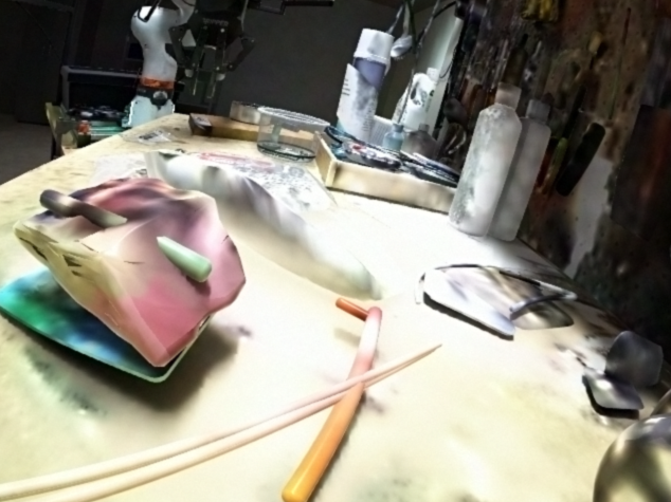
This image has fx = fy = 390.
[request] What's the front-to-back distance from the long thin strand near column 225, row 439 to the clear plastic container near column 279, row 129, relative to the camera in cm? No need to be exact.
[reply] 45 cm
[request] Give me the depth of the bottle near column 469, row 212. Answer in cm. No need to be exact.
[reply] 44 cm
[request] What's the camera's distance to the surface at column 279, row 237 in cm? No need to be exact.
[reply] 22 cm
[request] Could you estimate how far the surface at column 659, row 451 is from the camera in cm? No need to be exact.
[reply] 8 cm
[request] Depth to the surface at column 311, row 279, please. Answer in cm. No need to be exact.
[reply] 24 cm
